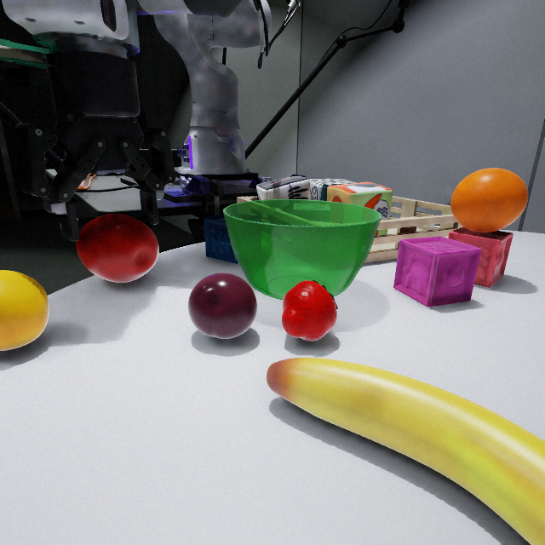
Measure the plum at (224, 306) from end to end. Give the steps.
Actual size ≈ 5.1 cm
Endpoints: (188, 306), (256, 306)
Apparent size = 256 - 188 = 68 px
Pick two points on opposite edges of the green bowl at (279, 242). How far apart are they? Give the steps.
Actual size ≈ 12.5 cm
Endpoints: (232, 249), (370, 249)
Apparent size = 370 - 232 = 138 px
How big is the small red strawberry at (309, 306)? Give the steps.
Actual size ≈ 4.5 cm
Endpoints: (308, 340), (311, 280)
Apparent size = √((311 - 308)² + (340 - 280)²) = 60 px
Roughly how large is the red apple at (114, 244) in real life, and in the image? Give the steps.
Actual size ≈ 7.5 cm
Endpoints: (90, 220), (144, 274)
Apparent size = √((144 - 90)² + (274 - 220)²) = 76 px
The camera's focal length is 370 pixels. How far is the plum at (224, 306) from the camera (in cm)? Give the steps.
Distance from the camera = focal length · actual size / apparent size = 370 · 5.1 / 68 = 27.7 cm
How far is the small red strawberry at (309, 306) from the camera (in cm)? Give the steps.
Distance from the camera = focal length · actual size / apparent size = 370 · 4.5 / 60 = 27.8 cm
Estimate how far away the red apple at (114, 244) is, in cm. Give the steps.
Distance from the camera = focal length · actual size / apparent size = 370 · 7.5 / 76 = 36.5 cm
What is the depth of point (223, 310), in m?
0.259
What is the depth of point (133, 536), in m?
0.141
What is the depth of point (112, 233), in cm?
35.3
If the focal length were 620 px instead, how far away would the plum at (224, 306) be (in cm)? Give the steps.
Distance from the camera = focal length · actual size / apparent size = 620 · 5.1 / 68 = 46.5 cm
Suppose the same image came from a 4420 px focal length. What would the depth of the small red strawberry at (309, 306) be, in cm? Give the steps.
Distance from the camera = focal length · actual size / apparent size = 4420 · 4.5 / 60 = 331.5 cm
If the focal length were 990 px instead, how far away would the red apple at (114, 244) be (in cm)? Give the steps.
Distance from the camera = focal length · actual size / apparent size = 990 · 7.5 / 76 = 97.7 cm
